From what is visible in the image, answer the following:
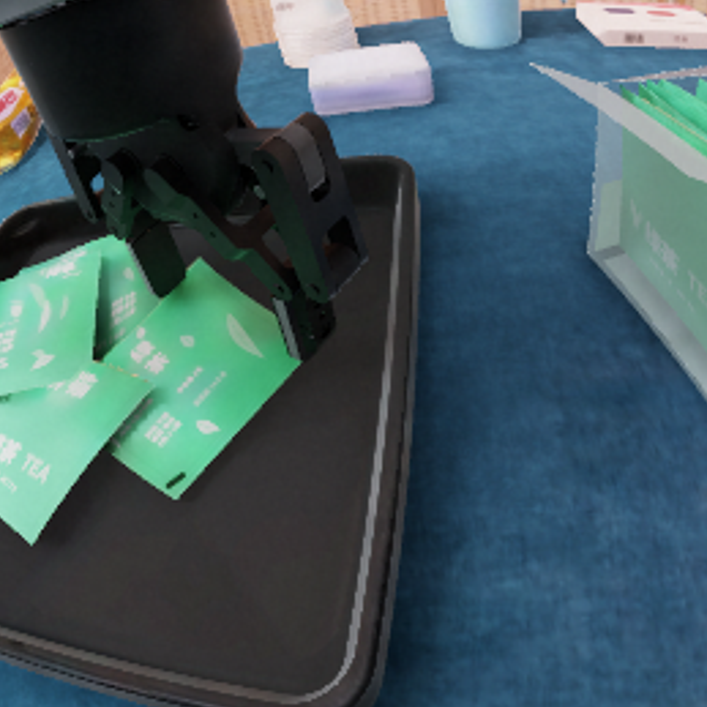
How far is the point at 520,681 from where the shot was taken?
166mm

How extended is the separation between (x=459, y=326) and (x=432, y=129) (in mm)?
188

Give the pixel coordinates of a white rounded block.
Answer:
(386, 77)

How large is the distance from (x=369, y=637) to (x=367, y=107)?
375 millimetres

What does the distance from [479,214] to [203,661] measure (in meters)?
0.258

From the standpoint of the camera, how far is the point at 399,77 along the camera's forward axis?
0.405 m

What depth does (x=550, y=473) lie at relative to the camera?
215 millimetres

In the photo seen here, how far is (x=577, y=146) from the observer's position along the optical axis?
36.1cm

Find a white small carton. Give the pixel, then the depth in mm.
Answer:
[697,36], 452 mm

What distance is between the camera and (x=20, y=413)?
0.255 meters

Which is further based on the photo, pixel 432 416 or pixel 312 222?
pixel 432 416

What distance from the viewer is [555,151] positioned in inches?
14.14

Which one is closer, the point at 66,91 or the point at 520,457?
the point at 66,91

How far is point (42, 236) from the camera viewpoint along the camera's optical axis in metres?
0.373

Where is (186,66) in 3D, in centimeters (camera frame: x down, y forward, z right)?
(-8.7, 16.3, -4.6)

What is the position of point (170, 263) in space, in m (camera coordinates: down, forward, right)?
(-0.046, 0.289, -0.090)

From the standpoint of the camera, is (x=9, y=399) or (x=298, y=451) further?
(x=9, y=399)

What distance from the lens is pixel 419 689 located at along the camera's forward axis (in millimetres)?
169

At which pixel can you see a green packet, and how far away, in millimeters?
[219, 358], 264 millimeters

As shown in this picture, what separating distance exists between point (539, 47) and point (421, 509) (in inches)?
17.54
